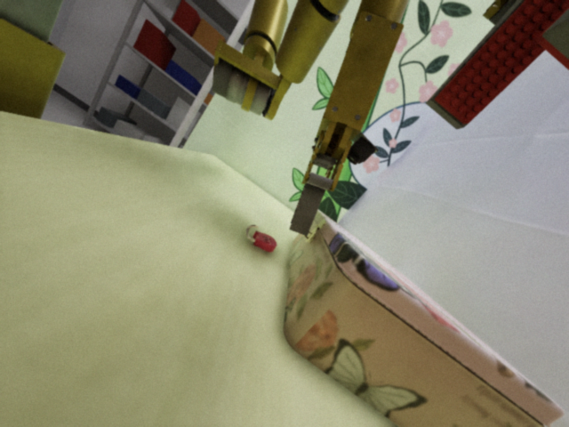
does the surface at (364, 157) exceed 0.084 metres in distance from the camera
Answer:
Yes
i need the depth for the pink floral butterfly box seen at (386, 323)
Use m.
Answer:
The camera is 0.110 metres from the pink floral butterfly box seen at (386, 323).
Give me the direct distance from the pink combination padlock seen at (259, 241) to the surface at (12, 269). Use m.
Answer:
It comes to 0.169 metres.
From the camera's point of view, is the surface at (92, 305) or the surface at (143, 170) farther away?
Answer:
The surface at (143, 170), it's more distant.
